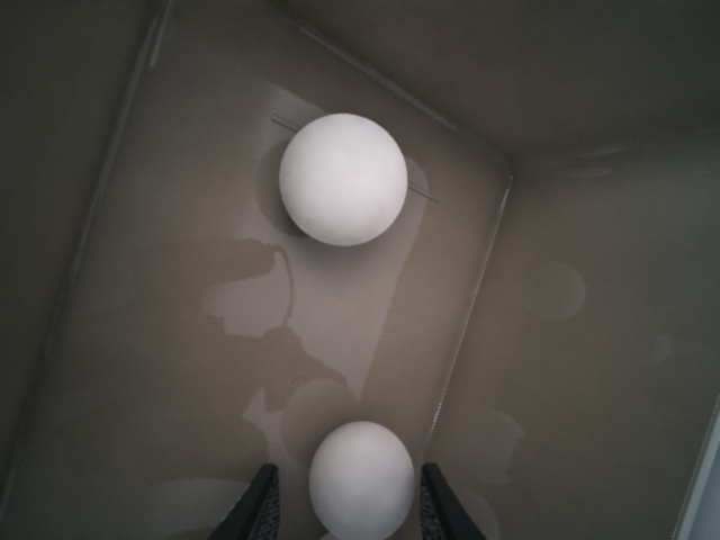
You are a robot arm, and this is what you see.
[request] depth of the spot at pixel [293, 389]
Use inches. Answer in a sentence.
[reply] Looking through the camera, the spot at pixel [293, 389] is about 5 inches away.
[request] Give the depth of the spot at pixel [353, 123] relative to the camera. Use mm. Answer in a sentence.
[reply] In camera coordinates, the spot at pixel [353, 123] has a depth of 97 millimeters.
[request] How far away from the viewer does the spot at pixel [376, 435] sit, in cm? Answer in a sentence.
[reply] In camera coordinates, the spot at pixel [376, 435] has a depth of 13 centimeters.
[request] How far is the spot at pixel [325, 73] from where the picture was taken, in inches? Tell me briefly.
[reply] The spot at pixel [325, 73] sits 5 inches from the camera.
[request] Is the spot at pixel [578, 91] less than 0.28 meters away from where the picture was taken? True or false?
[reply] True
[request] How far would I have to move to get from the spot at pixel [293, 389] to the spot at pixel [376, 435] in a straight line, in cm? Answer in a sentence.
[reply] The spot at pixel [376, 435] lies at a distance from the spot at pixel [293, 389] of about 4 centimeters.
